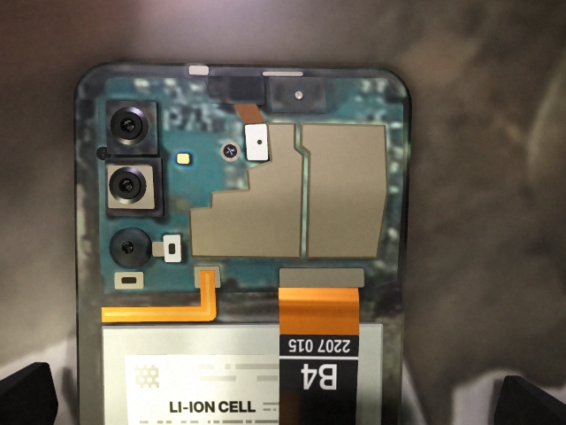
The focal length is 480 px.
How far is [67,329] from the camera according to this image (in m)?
0.114

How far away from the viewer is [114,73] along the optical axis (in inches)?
4.10

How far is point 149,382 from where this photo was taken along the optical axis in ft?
0.352

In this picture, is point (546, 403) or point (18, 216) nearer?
point (546, 403)

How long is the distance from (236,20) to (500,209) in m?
0.074

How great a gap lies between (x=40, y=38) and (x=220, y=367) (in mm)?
84

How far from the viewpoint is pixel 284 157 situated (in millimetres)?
104

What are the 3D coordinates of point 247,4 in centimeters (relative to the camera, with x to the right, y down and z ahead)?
(-0.8, -4.6, 10.8)

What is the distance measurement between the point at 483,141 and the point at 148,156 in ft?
0.247

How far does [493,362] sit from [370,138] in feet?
0.200

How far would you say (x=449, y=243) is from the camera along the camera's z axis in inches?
4.42

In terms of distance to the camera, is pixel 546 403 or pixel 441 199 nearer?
pixel 546 403

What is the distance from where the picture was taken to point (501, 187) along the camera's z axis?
0.366 feet

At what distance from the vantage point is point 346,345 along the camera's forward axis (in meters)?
0.106

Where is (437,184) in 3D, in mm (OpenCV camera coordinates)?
(36, -6, 111)

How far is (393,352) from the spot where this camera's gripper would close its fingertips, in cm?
2.8

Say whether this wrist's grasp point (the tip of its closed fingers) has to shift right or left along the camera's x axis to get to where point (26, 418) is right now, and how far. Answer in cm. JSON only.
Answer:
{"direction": "left", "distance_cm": 5.0}

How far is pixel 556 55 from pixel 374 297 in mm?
68

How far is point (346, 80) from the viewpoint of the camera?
0.104 m

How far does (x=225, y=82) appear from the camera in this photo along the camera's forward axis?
103 millimetres

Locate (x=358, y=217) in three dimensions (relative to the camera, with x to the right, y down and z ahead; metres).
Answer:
(0.016, 0.001, 0.105)

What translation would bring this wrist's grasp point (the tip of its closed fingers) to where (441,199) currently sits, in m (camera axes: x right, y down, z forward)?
(0.038, -0.043, 0.004)

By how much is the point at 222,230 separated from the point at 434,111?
5.5cm
